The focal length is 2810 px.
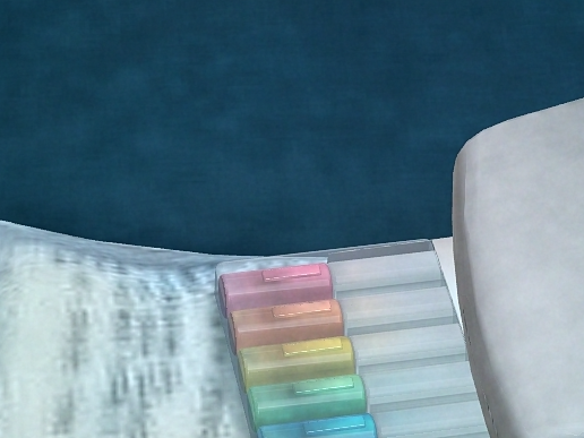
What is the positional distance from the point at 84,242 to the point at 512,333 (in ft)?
1.607

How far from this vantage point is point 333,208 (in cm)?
92.4

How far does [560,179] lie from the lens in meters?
0.426

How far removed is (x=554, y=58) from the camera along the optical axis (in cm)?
97.4

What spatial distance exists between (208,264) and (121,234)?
4.7cm

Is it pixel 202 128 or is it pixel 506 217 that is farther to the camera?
pixel 202 128

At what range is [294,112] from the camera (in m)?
0.954

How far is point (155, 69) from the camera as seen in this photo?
0.967 meters

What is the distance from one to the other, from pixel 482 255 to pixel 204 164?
20.41 inches

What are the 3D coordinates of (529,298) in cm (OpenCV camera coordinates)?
(3.5, 1.2, 41.3)

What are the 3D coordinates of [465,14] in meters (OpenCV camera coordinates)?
(0.061, -0.072, 0.988)

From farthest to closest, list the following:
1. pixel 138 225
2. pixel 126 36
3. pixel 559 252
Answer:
pixel 126 36 → pixel 138 225 → pixel 559 252

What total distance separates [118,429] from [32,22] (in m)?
0.212

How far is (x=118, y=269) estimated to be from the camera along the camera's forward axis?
0.875m

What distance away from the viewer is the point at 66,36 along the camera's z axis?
0.977 meters

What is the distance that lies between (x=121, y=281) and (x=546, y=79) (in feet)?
0.605

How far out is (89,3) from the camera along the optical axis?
0.988 m

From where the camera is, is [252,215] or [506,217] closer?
[506,217]

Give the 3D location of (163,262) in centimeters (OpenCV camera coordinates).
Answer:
(-4.0, 1.4, 88.6)

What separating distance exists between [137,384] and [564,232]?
0.421 metres

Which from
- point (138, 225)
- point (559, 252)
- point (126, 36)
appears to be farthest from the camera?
point (126, 36)

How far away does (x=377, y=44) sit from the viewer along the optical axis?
977 mm

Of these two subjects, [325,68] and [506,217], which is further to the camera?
[325,68]
